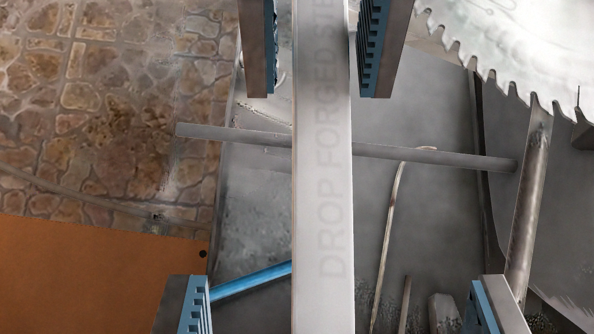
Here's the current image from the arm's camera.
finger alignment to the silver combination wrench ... Left 0.2 cm, then up 1.0 cm.
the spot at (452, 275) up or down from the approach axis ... Down.
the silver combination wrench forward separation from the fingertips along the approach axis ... 3.7 cm.
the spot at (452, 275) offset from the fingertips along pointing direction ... 31.0 cm.
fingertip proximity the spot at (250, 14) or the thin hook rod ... The spot at (250, 14).
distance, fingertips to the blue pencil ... 36.0 cm.
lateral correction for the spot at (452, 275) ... Right 12.4 cm.
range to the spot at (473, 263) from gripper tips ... 42.8 cm.
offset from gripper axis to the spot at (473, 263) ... Right 14.4 cm, then down 24.4 cm.
